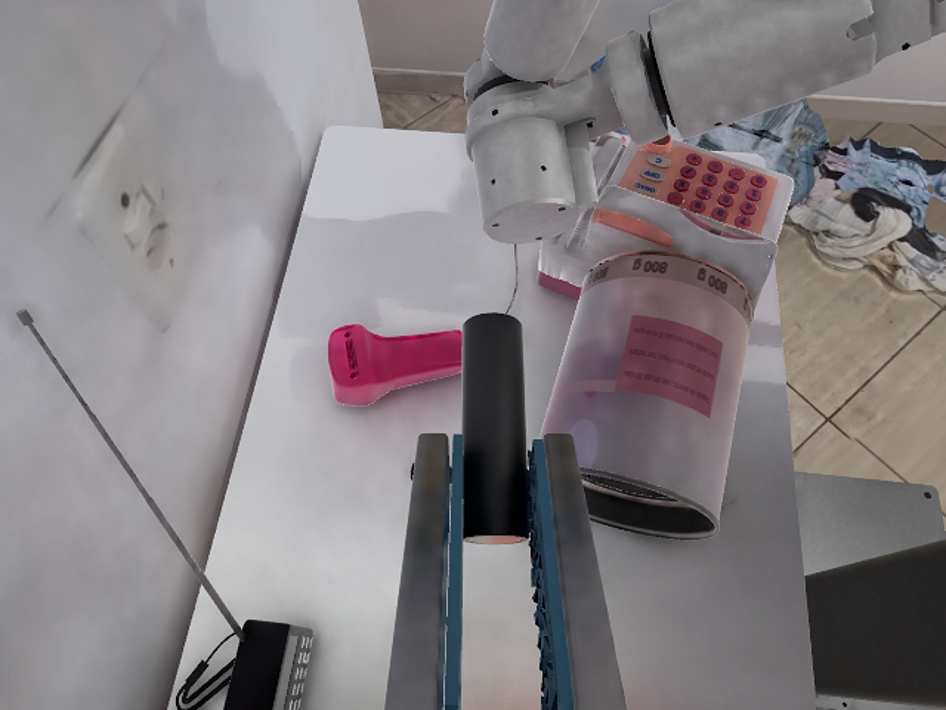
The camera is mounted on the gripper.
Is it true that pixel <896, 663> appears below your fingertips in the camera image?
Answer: Yes.
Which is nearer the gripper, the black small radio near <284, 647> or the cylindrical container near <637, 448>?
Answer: The hand is nearer to either the cylindrical container near <637, 448> or the black small radio near <284, 647>, and that one is the cylindrical container.
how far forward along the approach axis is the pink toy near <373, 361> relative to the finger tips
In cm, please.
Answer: In the gripper's forward direction, the gap from the tips to the pink toy near <373, 361> measures 30.7cm.
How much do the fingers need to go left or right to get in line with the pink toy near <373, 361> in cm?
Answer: To line the gripper up with the pink toy near <373, 361>, it needs to move 8.3cm left.
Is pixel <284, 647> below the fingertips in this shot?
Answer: Yes.
